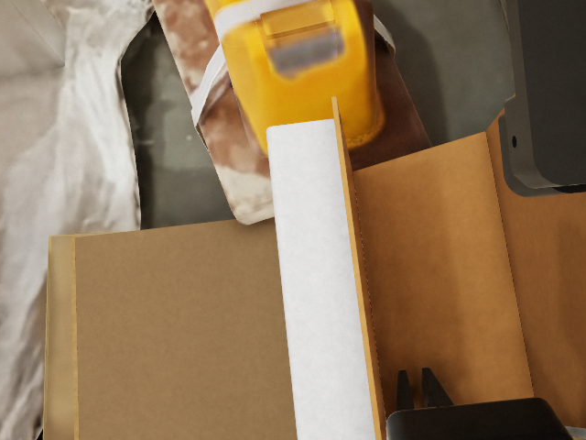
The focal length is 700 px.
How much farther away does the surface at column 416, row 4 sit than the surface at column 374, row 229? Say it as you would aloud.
one hundred eighteen millimetres

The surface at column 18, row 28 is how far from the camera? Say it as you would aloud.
three hundred eighty-nine millimetres

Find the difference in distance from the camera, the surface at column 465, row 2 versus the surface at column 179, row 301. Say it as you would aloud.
seventy-six millimetres

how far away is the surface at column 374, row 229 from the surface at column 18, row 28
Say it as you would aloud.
two hundred twenty-eight millimetres

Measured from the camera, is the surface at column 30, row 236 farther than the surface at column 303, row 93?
yep

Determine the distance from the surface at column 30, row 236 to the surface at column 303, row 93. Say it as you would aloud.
two hundred ten millimetres

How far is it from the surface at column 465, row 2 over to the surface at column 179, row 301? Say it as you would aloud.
two hundred sixty-five millimetres

